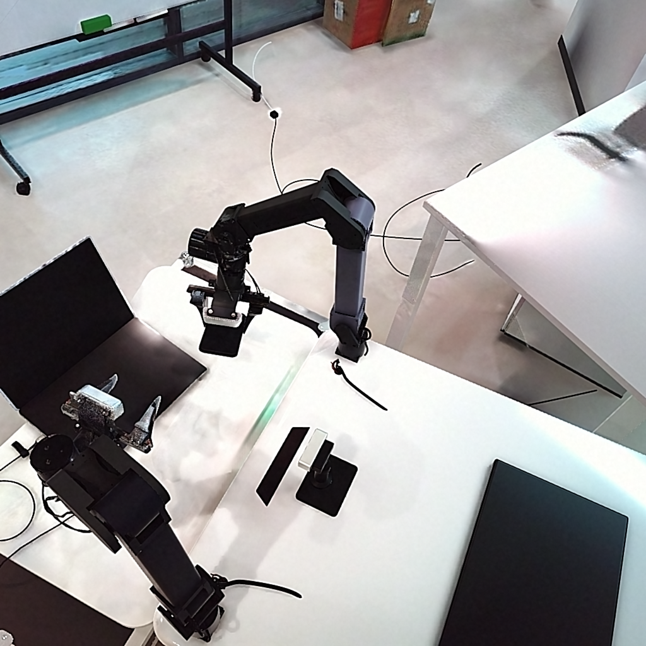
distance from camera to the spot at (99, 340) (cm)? 130.3 centimetres
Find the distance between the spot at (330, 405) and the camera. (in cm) 121.3 centimetres
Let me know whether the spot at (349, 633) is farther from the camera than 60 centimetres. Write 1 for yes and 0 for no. 1
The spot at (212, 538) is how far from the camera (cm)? 103.2 centimetres
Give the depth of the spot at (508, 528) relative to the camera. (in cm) 106.1 centimetres
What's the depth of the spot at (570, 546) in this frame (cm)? 105.0 centimetres
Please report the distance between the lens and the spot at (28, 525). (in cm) 107.3 centimetres
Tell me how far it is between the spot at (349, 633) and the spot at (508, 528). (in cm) 33.8 centimetres
